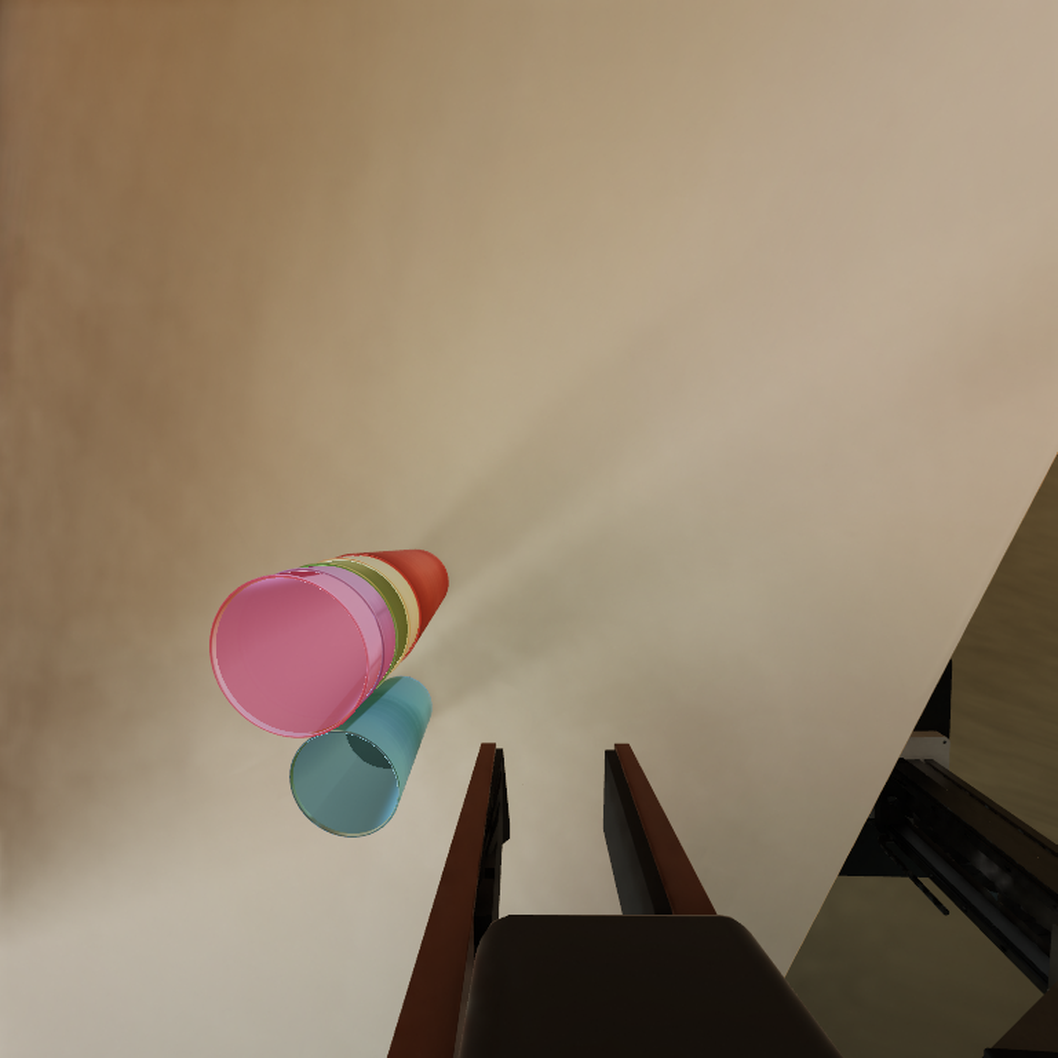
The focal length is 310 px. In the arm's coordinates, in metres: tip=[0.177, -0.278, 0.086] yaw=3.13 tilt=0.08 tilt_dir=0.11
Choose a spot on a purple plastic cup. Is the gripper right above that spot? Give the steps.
Purple plastic cup: pixel (372, 599)
Where the gripper would land: (554, 596)
Gap right in the image ~ -0.087 m
Gap up in the image ~ 0.035 m
Image right, in the arm's axes = (cos(yaw), sin(yaw)) = (cos(3.13), sin(3.13)) = (-1.000, 0.012)
Image up, in the arm's axes = (-sin(yaw), cos(yaw)) = (-0.012, -1.000)
Move = gap right * image right + gap up * image up = -0.087 * (-1.000, 0.012) + 0.035 * (-0.012, -1.000) = (0.087, -0.036) m
New position = tip + move = (0.177, -0.278) + (0.087, -0.036) = (0.264, -0.314) m
Length of the move = sqrt(0.087**2 + (-0.036)**2) = 0.094 m
Lined up (within 0.02 m)? 0.094 >= 0.02, so no
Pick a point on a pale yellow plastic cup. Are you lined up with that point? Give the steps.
Pale yellow plastic cup: pixel (405, 593)
Where the gripper would land: (554, 596)
Gap right in the image ~ -0.084 m
Gap up in the image ~ 0.030 m
Image right, in the arm's axes = (cos(yaw), sin(yaw)) = (cos(3.13), sin(3.13)) = (-1.000, 0.012)
Image up, in the arm's axes = (-sin(yaw), cos(yaw)) = (-0.012, -1.000)
Move = gap right * image right + gap up * image up = -0.084 * (-1.000, 0.012) + 0.030 * (-0.012, -1.000) = (0.084, -0.031) m
New position = tip + move = (0.177, -0.278) + (0.084, -0.031) = (0.261, -0.309) m
Length of the move = sqrt(0.084**2 + (-0.031)**2) = 0.090 m
Lined up (within 0.02 m)? 0.090 >= 0.02, so no
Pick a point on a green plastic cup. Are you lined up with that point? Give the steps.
Green plastic cup: pixel (374, 582)
Where the gripper would land: (554, 596)
Gap right in the image ~ -0.091 m
Gap up in the image ~ 0.041 m
Image right, in the arm's axes = (cos(yaw), sin(yaw)) = (cos(3.13), sin(3.13)) = (-1.000, 0.012)
Image up, in the arm's axes = (-sin(yaw), cos(yaw)) = (-0.012, -1.000)
Move = gap right * image right + gap up * image up = -0.091 * (-1.000, 0.012) + 0.041 * (-0.012, -1.000) = (0.091, -0.042) m
New position = tip + move = (0.177, -0.278) + (0.091, -0.042) = (0.268, -0.320) m
Length of the move = sqrt(0.091**2 + (-0.042)**2) = 0.100 m
Lined up (within 0.02 m)? 0.100 >= 0.02, so no
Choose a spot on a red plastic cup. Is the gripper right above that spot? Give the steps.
Red plastic cup: pixel (430, 594)
Where the gripper would land: (554, 596)
Gap right in the image ~ -0.083 m
Gap up in the image ~ 0.020 m
Image right, in the arm's axes = (cos(yaw), sin(yaw)) = (cos(3.13), sin(3.13)) = (-1.000, 0.012)
Image up, in the arm's axes = (-sin(yaw), cos(yaw)) = (-0.012, -1.000)
Move = gap right * image right + gap up * image up = -0.083 * (-1.000, 0.012) + 0.020 * (-0.012, -1.000) = (0.083, -0.021) m
New position = tip + move = (0.177, -0.278) + (0.083, -0.021) = (0.260, -0.299) m
Length of the move = sqrt(0.083**2 + (-0.021)**2) = 0.086 m
Lined up (within 0.02 m)? 0.086 >= 0.02, so no
